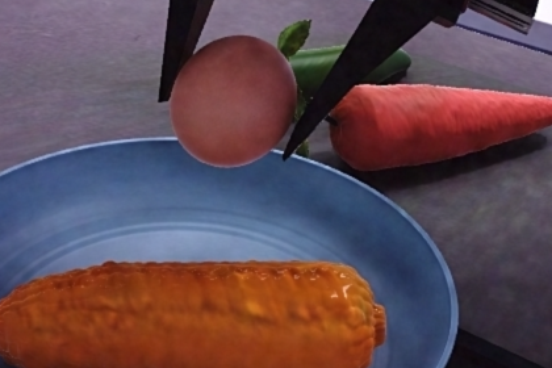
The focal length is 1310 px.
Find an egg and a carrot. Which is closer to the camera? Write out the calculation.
Egg: pixel (239, 124), depth ≈ 45.4 cm
Carrot: pixel (401, 118), depth ≈ 60.9 cm
Compare the depths: 45.4 < 60.9
Answer: egg
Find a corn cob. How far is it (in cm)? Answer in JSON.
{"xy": [239, 313], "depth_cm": 43.4}
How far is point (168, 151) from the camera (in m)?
0.56
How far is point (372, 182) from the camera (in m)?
0.62
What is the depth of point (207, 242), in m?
0.54
